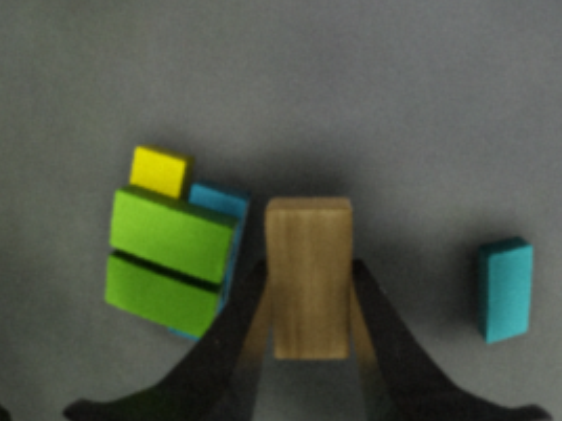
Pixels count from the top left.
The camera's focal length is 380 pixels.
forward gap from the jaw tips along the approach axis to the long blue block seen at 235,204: 4.2 cm.
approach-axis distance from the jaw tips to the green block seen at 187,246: 2.2 cm.
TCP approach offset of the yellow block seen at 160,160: 5.0 cm.
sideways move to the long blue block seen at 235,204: Left: 3.3 cm.
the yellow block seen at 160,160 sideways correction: Left: 6.8 cm.
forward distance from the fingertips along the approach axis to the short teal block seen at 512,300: 2.0 cm.
